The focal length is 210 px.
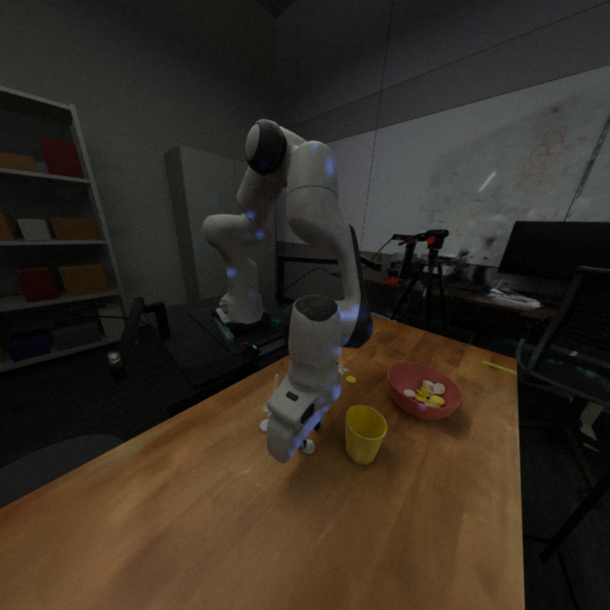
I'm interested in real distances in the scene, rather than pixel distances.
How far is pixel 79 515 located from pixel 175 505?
135 mm

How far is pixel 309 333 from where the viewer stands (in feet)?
1.019

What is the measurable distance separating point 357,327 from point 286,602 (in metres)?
0.368

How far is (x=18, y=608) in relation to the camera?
0.796 ft

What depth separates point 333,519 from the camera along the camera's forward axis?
1.078 feet

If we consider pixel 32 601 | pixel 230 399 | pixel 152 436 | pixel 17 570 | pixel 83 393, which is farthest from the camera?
pixel 83 393

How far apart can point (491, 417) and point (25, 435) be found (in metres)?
2.202

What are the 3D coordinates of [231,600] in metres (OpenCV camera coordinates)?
(-0.088, 0.355, 0.255)

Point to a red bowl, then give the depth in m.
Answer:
(403, 374), 0.623 m

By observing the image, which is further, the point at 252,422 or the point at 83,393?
the point at 83,393

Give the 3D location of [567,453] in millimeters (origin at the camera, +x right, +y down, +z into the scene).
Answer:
(1539, 868, 1240)

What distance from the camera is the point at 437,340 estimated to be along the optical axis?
89.1 centimetres

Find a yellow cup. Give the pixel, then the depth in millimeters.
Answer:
[362,426], 447 millimeters

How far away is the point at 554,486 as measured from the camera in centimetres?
107.0

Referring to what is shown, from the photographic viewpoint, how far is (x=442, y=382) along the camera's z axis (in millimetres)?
574

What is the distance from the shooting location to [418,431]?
480mm

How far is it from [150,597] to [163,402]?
4.845 ft

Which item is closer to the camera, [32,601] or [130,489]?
[32,601]

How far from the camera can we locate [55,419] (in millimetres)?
1298
